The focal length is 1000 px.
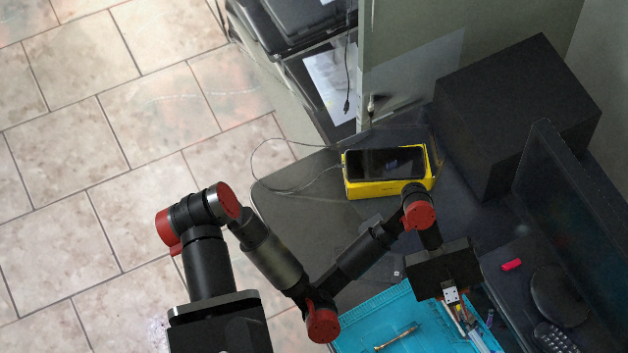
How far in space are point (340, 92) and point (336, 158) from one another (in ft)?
1.039

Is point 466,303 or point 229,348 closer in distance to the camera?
point 229,348

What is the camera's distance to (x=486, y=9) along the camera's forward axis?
2238 mm

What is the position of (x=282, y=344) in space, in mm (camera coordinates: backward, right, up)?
(-2894, -93, -489)

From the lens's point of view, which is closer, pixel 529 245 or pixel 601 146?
pixel 529 245

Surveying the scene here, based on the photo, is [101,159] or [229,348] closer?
[229,348]

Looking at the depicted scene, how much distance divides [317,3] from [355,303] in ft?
3.043

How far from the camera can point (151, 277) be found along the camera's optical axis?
118.26 inches

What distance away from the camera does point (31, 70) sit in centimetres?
336.0

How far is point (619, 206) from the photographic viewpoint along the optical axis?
2.285 metres

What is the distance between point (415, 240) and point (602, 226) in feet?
1.965

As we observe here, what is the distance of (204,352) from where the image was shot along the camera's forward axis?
155.8cm

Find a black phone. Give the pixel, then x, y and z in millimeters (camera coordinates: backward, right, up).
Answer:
[377, 160], at (-2279, 145, 37)

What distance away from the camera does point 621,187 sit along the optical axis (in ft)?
8.762

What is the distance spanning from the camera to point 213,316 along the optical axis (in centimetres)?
163.7

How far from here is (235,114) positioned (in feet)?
10.678

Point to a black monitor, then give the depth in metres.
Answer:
(548, 182), 1.872 metres

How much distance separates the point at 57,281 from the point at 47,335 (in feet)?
0.555

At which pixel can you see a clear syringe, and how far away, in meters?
[469,331], 2.136 meters

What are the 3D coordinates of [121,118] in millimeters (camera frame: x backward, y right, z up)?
(-3262, -631, 191)
